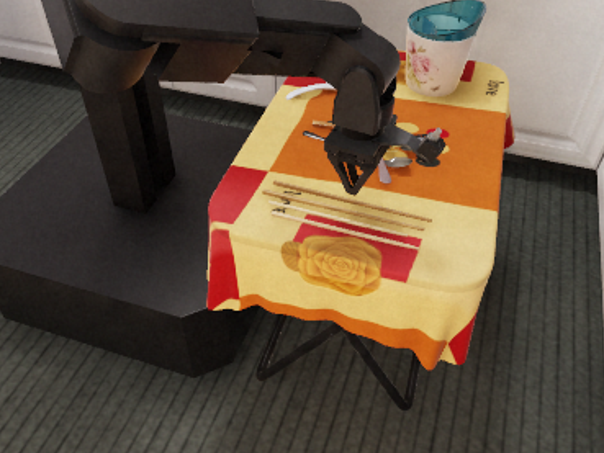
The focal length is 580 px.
Question: Which has more distance from the camera: the tablecloth at (x=241, y=267) or the surface at (x=446, y=64)?
Answer: The surface at (x=446, y=64) lies farther out.

Question: Which has more distance from the camera: the surface at (x=215, y=31) or the white floral utensil holder at (x=442, y=58)?
Answer: The white floral utensil holder at (x=442, y=58) lies farther out.

Question: Which has more distance from the camera: the surface at (x=249, y=95) or the surface at (x=121, y=372)?
Answer: The surface at (x=249, y=95) lies farther out.

Question: Which has more distance from the camera: the surface at (x=387, y=385) or the surface at (x=4, y=120)?
Answer: The surface at (x=4, y=120) lies farther out.

Question: Does the gap between the lens and the surface at (x=56, y=383) exceed 0.8 m? Answer yes or no.
Answer: Yes

